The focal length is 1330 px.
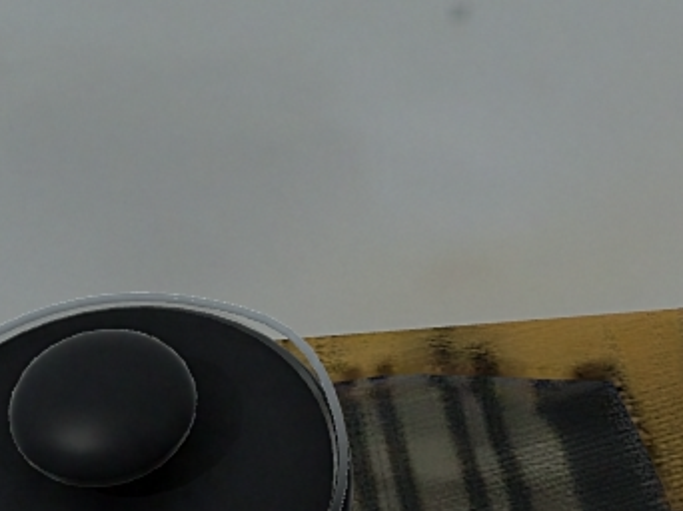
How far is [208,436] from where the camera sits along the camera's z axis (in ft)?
0.69

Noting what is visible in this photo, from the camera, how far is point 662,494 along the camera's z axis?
37.3cm

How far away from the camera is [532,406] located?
0.40m

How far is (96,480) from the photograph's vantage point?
0.19 meters

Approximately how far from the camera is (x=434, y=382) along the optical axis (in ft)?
1.32

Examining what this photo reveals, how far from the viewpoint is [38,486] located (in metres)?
0.21

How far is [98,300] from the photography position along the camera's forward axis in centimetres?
23.3

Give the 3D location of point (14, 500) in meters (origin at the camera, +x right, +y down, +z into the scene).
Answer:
(-0.048, 0.036, 0.204)

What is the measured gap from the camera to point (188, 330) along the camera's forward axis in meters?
0.23

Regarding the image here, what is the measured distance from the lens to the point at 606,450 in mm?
385
